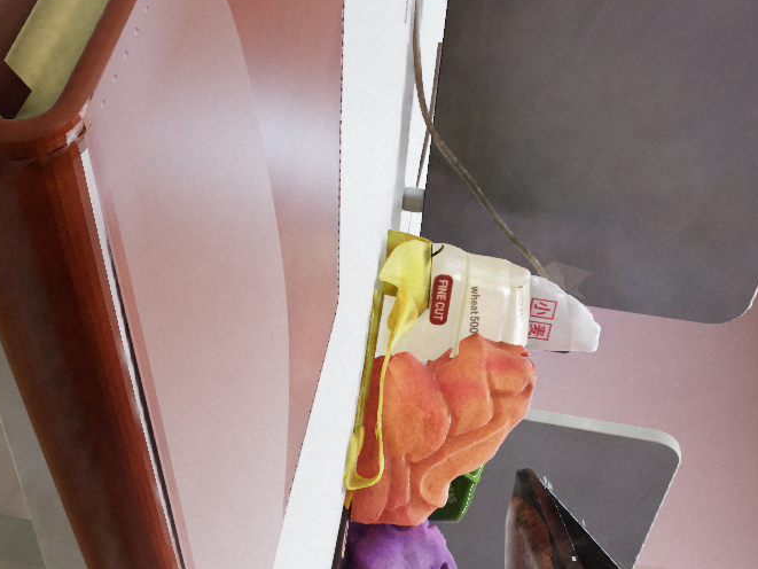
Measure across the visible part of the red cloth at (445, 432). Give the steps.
Physical size ≈ 16.3 cm
Opposite edges: (421, 522), (472, 333)
Apparent size = √((472 - 421)² + (522 - 333)²) = 196 px
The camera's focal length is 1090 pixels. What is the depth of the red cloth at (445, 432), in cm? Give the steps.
Depth = focal length · physical size / apparent size = 1090 · 16.3 / 196 = 90.6 cm
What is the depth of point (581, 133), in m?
0.961
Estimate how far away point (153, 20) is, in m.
0.121
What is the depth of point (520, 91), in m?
0.946
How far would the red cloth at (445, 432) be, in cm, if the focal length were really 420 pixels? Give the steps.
Depth = focal length · physical size / apparent size = 420 · 16.3 / 196 = 34.9 cm
